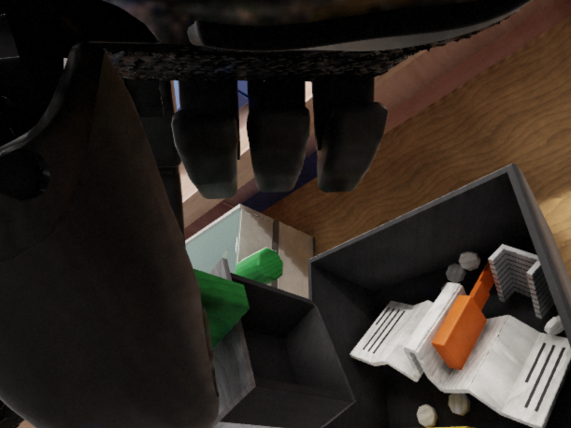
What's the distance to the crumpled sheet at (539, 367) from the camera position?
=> Approximately 186 millimetres.
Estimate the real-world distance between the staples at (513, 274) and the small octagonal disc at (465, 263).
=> Approximately 32 millimetres.
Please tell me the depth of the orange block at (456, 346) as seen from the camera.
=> Approximately 198 millimetres.
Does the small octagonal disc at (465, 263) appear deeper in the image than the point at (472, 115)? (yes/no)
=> No.
